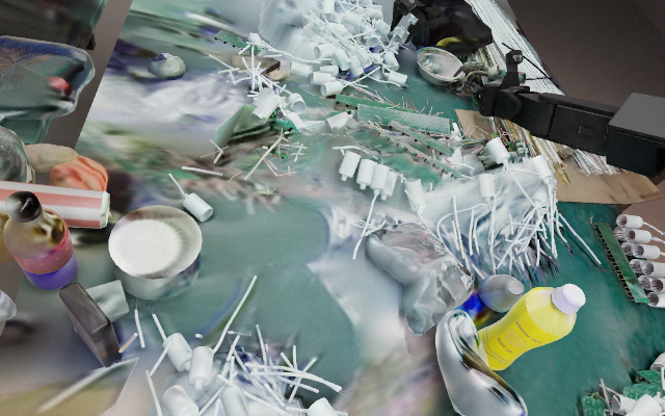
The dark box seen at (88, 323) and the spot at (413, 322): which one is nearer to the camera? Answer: The dark box seen at (88, 323)
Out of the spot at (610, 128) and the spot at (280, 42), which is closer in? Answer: The spot at (610, 128)
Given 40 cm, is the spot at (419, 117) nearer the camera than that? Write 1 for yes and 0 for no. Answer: 0
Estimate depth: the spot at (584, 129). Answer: 76.4 cm
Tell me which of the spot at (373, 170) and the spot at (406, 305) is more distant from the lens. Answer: The spot at (373, 170)
